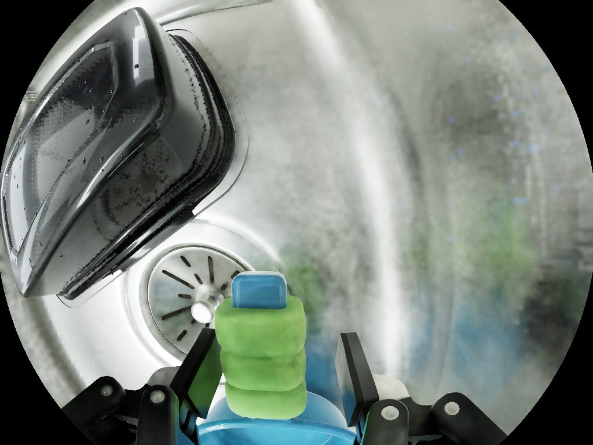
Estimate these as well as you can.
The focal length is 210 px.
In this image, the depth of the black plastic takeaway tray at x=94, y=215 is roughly fifty-six millimetres.
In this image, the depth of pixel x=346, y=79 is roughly ninety-four millimetres.
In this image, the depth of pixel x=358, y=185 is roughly one hundred two millimetres.
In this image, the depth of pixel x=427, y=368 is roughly eighty-six millimetres.
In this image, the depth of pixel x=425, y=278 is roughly eighty-seven millimetres.
